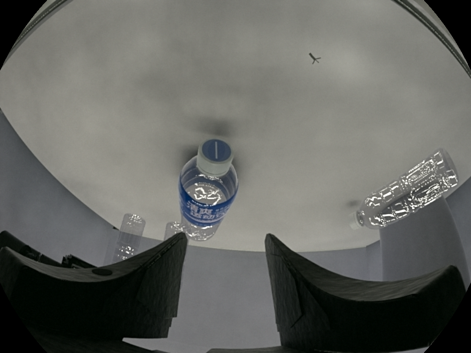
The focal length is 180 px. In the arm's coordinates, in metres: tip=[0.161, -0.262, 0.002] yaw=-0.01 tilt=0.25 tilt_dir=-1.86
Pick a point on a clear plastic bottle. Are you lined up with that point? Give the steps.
Clear plastic bottle: at (198, 225)
Where the gripper would land: (230, 163)
Error right in the image ≈ -0.040 m
Error up in the image ≈ -0.090 m
Image right, in the arm's axes = (cos(yaw), sin(yaw)) = (cos(-0.01), sin(-0.01)) = (1.000, -0.010)
Image up, in the arm's axes = (-sin(yaw), cos(yaw)) = (0.010, 1.000)
Move = error right × image right + error up × image up = -0.040 × (1.000, -0.010) + (-0.090) × (0.010, 1.000) = (-0.041, -0.090) m
New position = tip + move = (0.161, -0.262) + (-0.041, -0.090) = (0.120, -0.352) m
Length of the move = √((-0.041)² + (-0.090)²) = 0.099 m
Lined up (within 0.02 m)? 0.099 ≥ 0.02, so no
